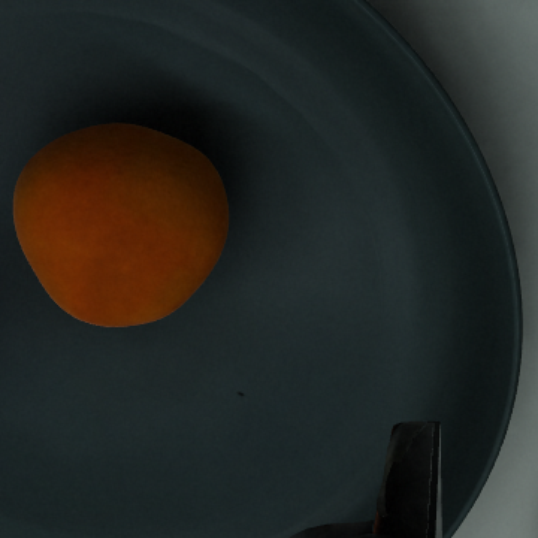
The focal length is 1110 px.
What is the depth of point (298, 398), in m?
0.349
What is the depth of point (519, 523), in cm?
37.5
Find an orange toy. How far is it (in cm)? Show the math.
Pixel: (136, 244)
Edge pixels: (31, 267), (218, 174)
Apparent span = √((218 - 31)² + (267 - 174)²) = 209 px
Physical span ≈ 5.4 cm
Distance from the camera = focal length · physical span / apparent span = 1110 · 5.4 / 209 = 28.7 cm
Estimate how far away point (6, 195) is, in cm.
32.2
